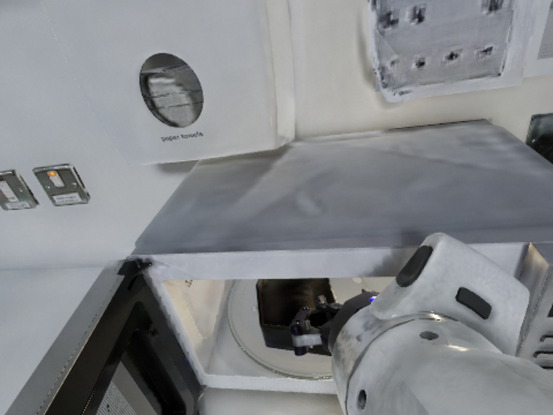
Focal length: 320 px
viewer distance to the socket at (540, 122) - 0.469 m
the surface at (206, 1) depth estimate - 0.322 m
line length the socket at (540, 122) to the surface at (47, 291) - 0.947 m
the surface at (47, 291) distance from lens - 0.692 m
